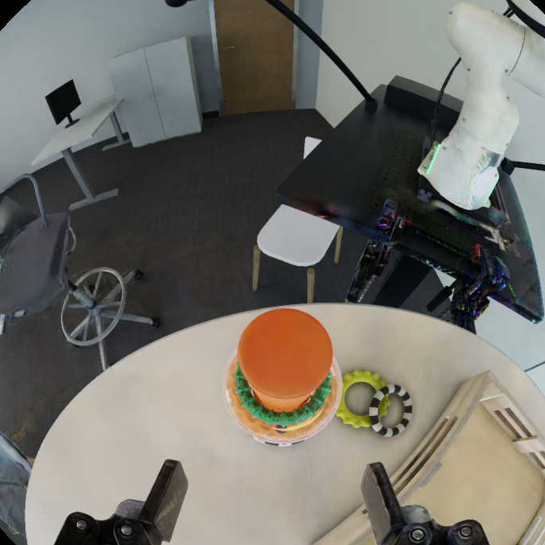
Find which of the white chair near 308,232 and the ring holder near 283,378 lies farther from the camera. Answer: the white chair
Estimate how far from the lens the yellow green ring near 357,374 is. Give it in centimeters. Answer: ~26.2 centimetres
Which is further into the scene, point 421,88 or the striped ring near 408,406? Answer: point 421,88
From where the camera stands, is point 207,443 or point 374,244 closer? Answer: point 207,443
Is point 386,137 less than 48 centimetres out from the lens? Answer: no
